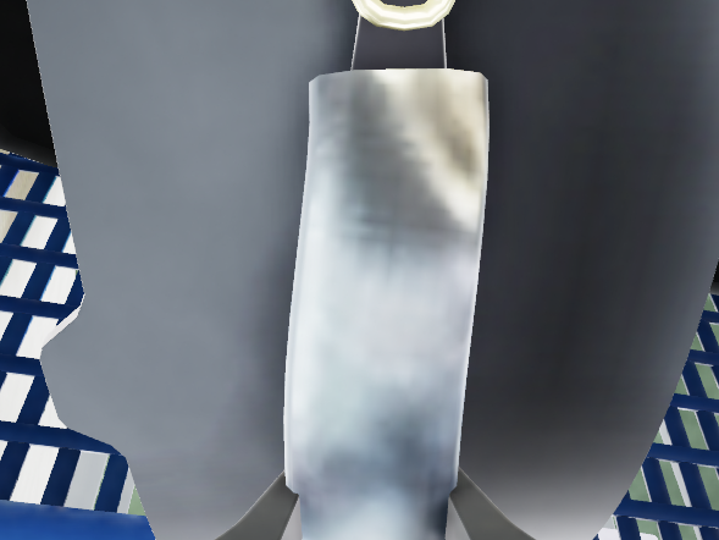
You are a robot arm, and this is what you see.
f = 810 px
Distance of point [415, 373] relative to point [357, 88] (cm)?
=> 4.4
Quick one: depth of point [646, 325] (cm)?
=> 16.5
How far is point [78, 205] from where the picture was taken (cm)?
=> 14.4
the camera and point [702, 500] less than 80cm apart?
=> yes
